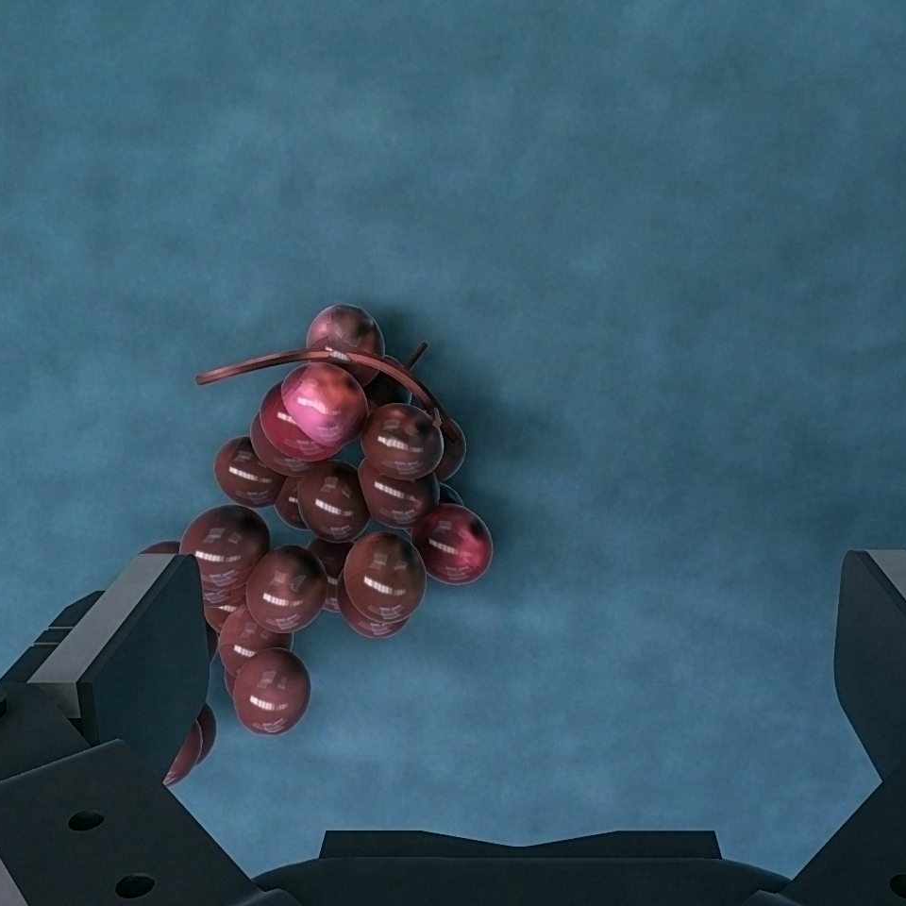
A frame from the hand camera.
Prompt: What horizontal-and-vertical displacement aligns the gripper with pixel [280, 658]? Tell me briefly.
Response: About 5.6 centimetres left and 5.8 centimetres down.

Prompt: Figure out the distance from the fingertips to the dark red grapes at [268, 467]. Tell me briefly.
Response: Something like 14.0 centimetres.

Prompt: If I want the fingers aimed exactly at pixel [301, 375], how do I shift them without going forward? Tell me briefly.
Response: 5.0 centimetres left and 0.8 centimetres up to line up with pixel [301, 375].

Prompt: Depth of pixel [301, 375] from the viewer? Tell me briefly.
Response: Maybe 24.8 centimetres.

Prompt: Figure out the distance from the fingertips to pixel [292, 477]. Tell me briefly.
Response: About 14.1 centimetres from pixel [292, 477].

Prompt: How far must the jaws travel forward to reach the level of pixel [280, 658]? Tell me briefly.
Response: Roughly 9.1 centimetres.

